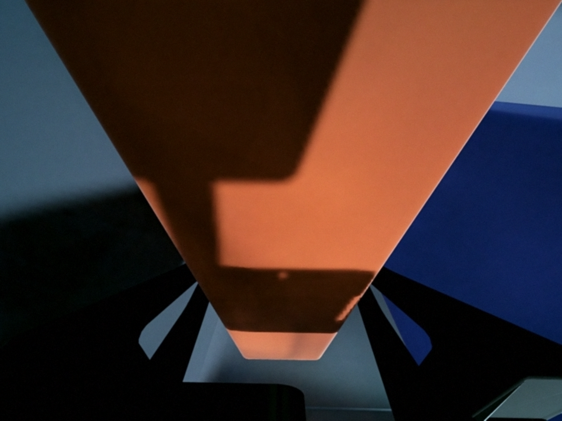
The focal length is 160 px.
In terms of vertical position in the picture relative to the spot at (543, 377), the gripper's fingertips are further up.
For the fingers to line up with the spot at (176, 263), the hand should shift 3.6 inches to the left.
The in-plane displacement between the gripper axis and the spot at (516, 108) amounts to 4.7 inches to the right and 3.5 inches up.
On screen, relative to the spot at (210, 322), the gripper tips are higher.
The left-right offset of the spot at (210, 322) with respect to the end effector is 3.5 inches to the left.
